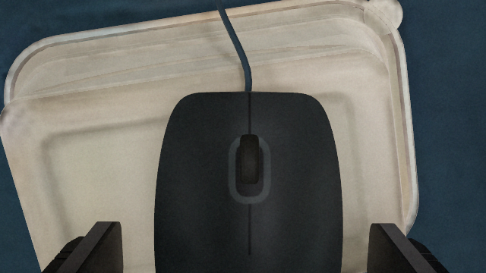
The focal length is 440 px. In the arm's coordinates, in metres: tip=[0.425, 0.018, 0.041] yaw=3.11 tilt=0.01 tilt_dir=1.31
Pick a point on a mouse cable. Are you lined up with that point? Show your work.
Mouse cable: pixel (247, 69)
Spot straight below the gripper: (245, 224)
Error right in the image ≈ 0.000 m
Error up in the image ≈ 0.059 m
Image right, in the arm's axes = (cos(yaw), sin(yaw)) = (cos(3.11), sin(3.11)) = (-1.000, 0.032)
Image up, in the arm's axes = (-sin(yaw), cos(yaw)) = (-0.032, -1.000)
Move = error right · image right + error up · image up = 0.000 · (-1.000, 0.032) + 0.059 · (-0.032, -1.000) = (-0.002, -0.059) m
Target = tip + move = (0.425, 0.018) + (-0.002, -0.059) = (0.423, -0.041) m
Length of the move = √((-0.002)² + (-0.059)²) = 0.059 m
Lined up (within 0.02 m)? 0.059 ≥ 0.02, so no
